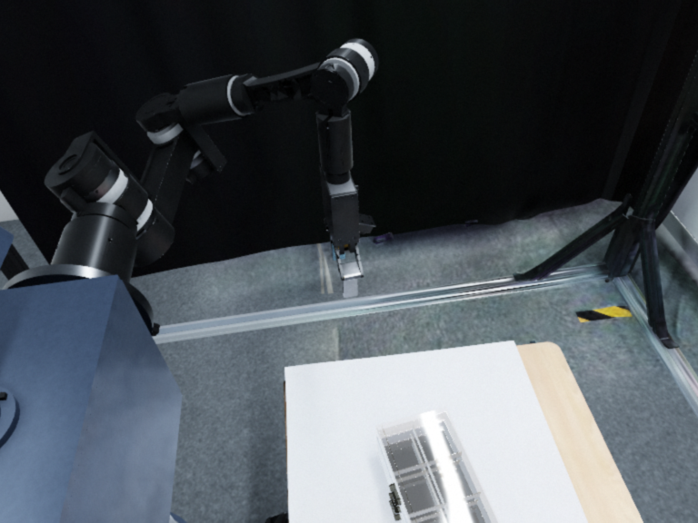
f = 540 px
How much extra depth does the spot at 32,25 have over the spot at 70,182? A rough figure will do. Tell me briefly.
0.8 meters more distance.
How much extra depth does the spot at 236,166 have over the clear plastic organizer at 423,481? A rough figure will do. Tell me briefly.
1.1 meters more distance.
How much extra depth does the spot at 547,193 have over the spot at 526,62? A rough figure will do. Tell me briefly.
0.4 meters more distance.
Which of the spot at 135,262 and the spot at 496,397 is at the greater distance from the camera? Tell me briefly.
Probably the spot at 496,397.
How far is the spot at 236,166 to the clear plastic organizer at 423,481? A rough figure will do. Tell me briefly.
roughly 1.4 meters
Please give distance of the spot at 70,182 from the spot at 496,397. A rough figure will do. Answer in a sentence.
That's roughly 0.8 meters.
